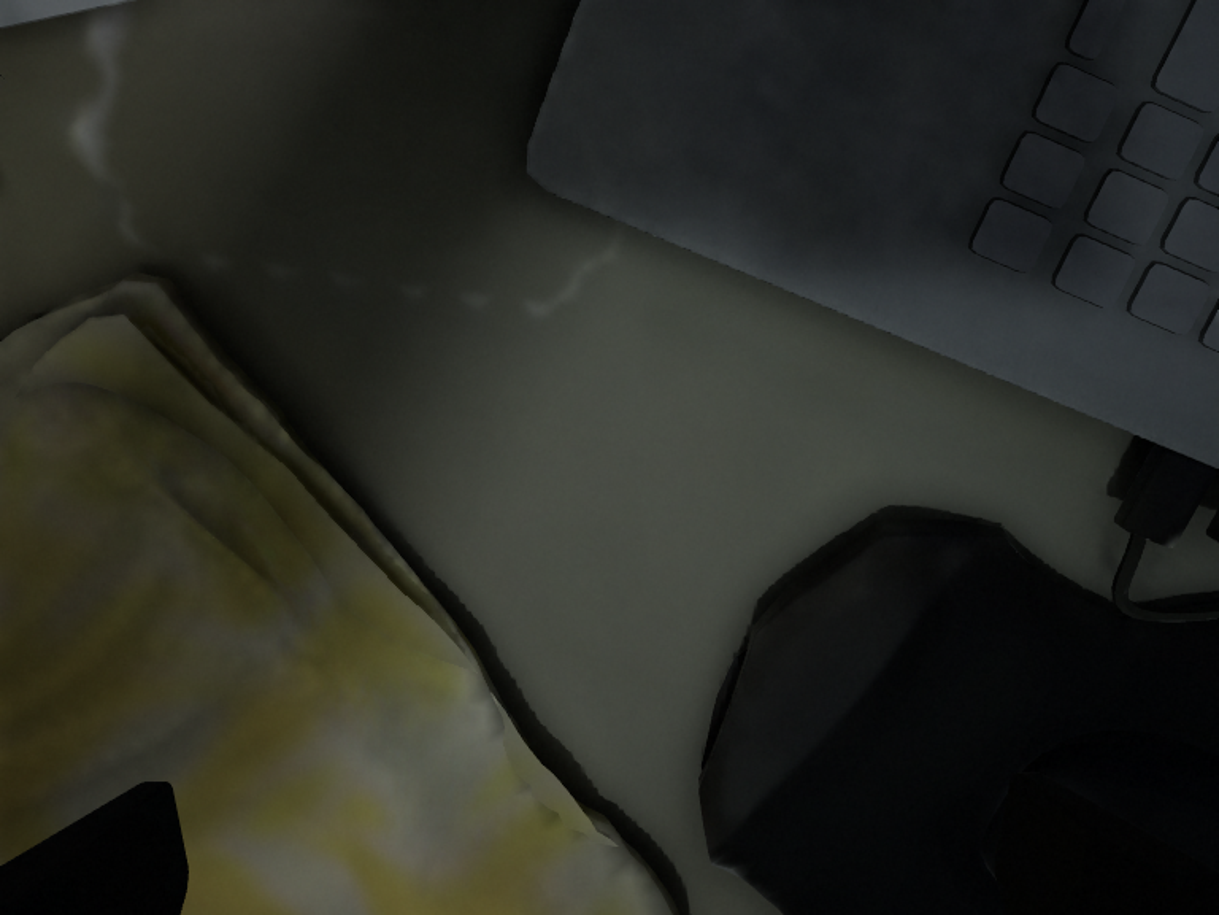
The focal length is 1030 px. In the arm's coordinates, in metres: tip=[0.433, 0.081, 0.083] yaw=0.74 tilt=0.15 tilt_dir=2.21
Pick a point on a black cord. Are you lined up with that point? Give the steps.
Black cord: pixel (1122, 593)
Where the gripper would land: (577, 463)
Error right in the picture ≈ 0.137 m
Error up in the picture ≈ -0.031 m
Picture right, in the arm's axes = (cos(yaw), sin(yaw)) = (cos(0.74), sin(0.74)) = (0.738, 0.674)
Picture up, in the arm's axes = (-sin(yaw), cos(yaw)) = (-0.674, 0.738)
Move = error right × picture right + error up × picture up = 0.137 × (0.738, 0.674) + (-0.031) × (-0.674, 0.738) = (0.122, 0.069) m
New position = tip + move = (0.433, 0.081) + (0.122, 0.069) = (0.555, 0.150) m
Distance to move = √(0.122² + 0.069²) = 0.140 m
Lined up (within 0.02 m)? 0.140 ≥ 0.02, so no
